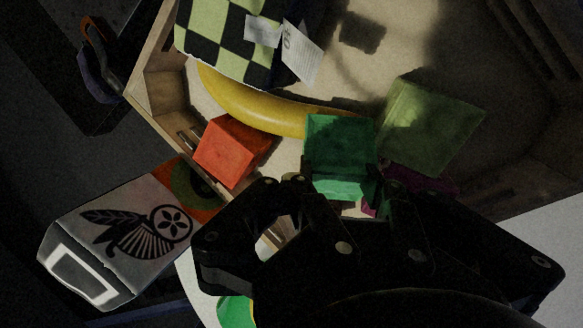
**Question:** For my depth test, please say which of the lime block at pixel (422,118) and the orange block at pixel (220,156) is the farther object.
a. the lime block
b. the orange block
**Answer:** b. the orange block

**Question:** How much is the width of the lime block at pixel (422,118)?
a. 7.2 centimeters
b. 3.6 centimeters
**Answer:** a. 7.2 centimeters

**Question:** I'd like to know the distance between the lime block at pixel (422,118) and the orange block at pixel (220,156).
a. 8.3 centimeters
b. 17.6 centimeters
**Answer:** b. 17.6 centimeters

